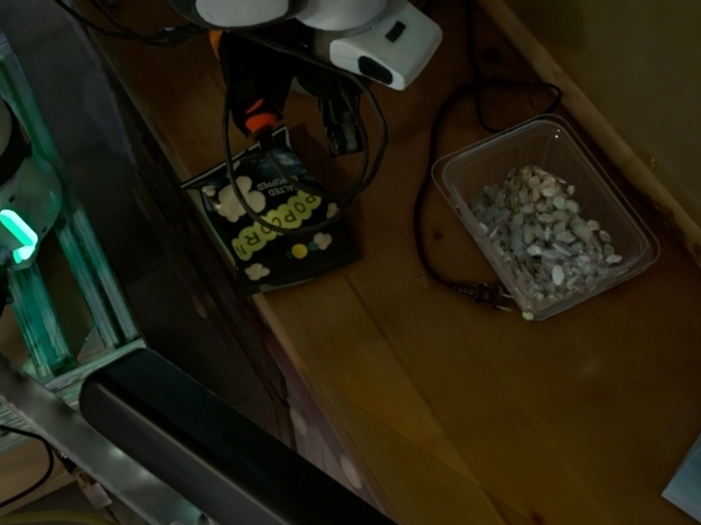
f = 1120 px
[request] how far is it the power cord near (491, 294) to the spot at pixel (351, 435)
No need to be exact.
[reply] roughly 0.19m
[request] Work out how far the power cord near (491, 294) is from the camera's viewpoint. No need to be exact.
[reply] Maybe 1.08m.
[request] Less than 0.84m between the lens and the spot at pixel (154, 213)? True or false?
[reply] False
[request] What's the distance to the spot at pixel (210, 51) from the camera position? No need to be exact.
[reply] The spot at pixel (210, 51) sits about 1.25m away.
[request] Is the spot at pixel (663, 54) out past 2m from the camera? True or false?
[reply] False
